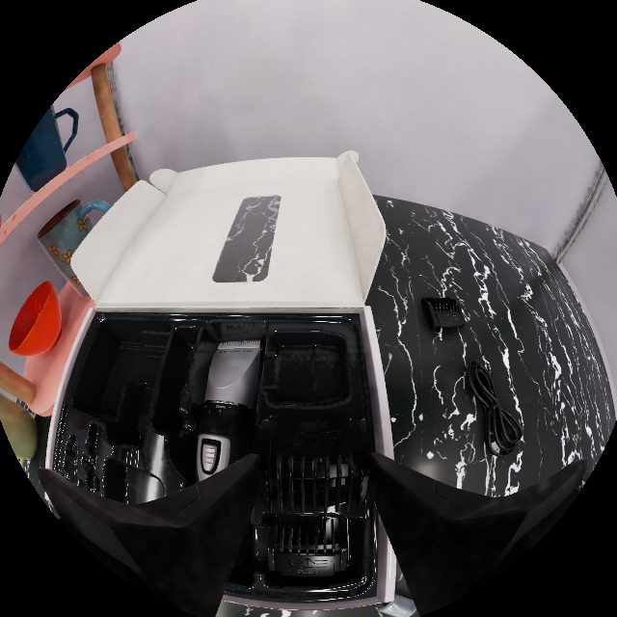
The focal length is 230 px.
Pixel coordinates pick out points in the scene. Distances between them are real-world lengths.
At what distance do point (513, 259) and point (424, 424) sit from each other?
39.4cm

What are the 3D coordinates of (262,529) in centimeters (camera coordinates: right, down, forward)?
(-2.8, 13.6, 8.9)

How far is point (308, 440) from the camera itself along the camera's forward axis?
8.5cm

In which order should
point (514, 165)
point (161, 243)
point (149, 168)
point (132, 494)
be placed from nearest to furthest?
point (132, 494)
point (161, 243)
point (514, 165)
point (149, 168)

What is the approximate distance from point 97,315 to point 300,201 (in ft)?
0.848

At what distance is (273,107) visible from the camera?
0.978ft

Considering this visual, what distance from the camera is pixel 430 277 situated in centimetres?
27.0

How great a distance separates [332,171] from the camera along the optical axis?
0.286 m

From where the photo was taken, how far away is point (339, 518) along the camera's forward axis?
0.308ft

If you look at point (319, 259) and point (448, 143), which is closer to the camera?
point (319, 259)

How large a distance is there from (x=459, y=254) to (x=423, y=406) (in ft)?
0.863

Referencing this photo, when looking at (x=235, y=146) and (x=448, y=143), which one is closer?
(x=448, y=143)

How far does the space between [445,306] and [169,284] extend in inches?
11.15

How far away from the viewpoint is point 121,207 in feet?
0.635

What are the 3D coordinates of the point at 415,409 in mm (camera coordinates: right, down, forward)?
(96, 90, 172)

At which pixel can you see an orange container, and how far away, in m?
(53, 305), 0.148 m

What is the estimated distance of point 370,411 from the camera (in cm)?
12.2

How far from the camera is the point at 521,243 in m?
0.356
